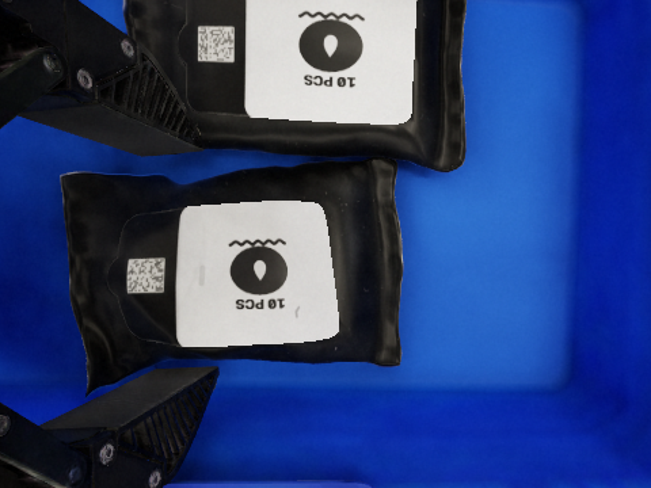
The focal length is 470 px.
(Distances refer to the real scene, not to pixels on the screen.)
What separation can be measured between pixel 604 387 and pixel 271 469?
14.1cm

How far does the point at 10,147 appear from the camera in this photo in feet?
0.718

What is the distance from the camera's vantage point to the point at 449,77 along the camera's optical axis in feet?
0.635

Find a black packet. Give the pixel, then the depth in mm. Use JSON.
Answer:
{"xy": [286, 266], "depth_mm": 182}

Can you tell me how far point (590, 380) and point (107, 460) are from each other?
189 millimetres

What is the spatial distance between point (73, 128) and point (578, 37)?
21.3 centimetres

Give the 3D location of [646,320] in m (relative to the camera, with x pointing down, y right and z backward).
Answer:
(0.030, 0.125, -0.171)

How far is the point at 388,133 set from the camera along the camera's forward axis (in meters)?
0.187

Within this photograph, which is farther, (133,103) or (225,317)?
(225,317)

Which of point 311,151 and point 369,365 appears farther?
point 369,365

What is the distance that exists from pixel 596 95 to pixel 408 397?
16.0 cm

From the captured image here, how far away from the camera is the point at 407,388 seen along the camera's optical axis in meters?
0.215

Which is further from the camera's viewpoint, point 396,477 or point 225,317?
point 225,317

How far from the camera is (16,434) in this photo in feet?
0.312

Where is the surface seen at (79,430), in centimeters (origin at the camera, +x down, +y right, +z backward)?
(4.7, -6.2, -12.5)

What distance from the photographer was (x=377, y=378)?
0.217 m

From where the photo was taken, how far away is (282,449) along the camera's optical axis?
17.5cm

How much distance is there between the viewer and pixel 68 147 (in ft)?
0.716
